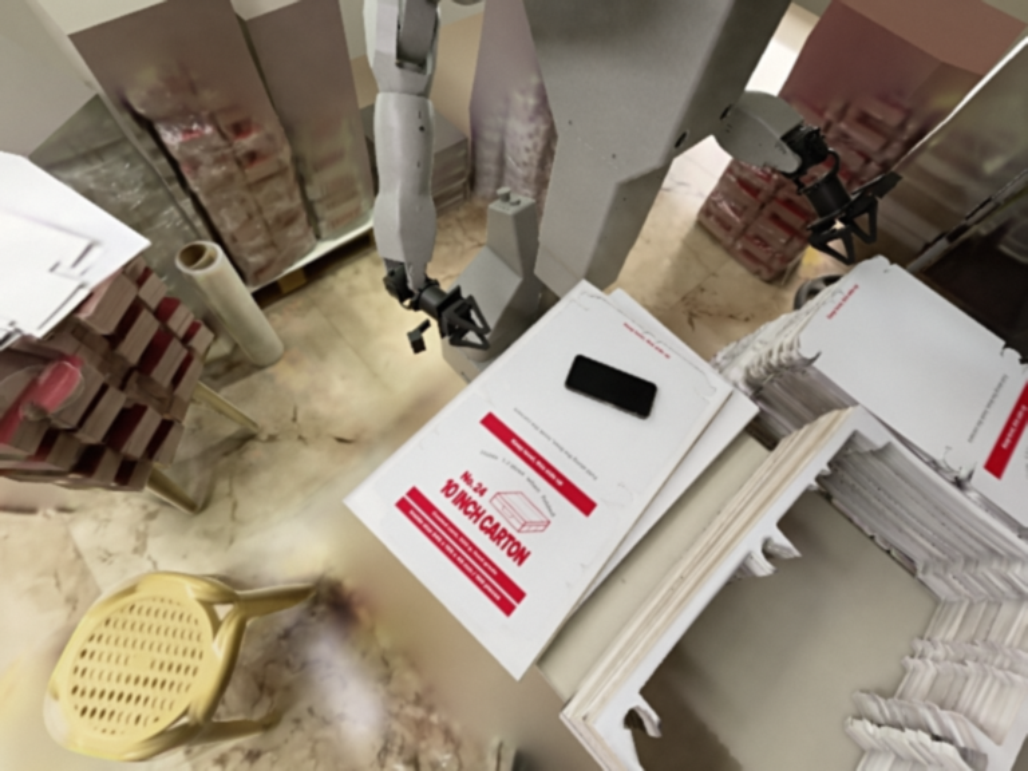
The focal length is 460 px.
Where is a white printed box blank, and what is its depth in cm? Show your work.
Position in the image: (518, 475)
Opposite edges: (437, 583), (633, 322)
Apparent span = sqrt((633 - 437)**2 + (583 - 322)**2) = 326 px
Actual span ~ 61.4 cm
Distance = focal length * actual span / apparent span = 460 * 61.4 / 326 = 86.6 cm
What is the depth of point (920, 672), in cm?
73.3
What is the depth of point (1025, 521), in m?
0.737
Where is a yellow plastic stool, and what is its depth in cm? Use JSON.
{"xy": [159, 640], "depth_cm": 90.8}
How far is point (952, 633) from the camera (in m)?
0.743
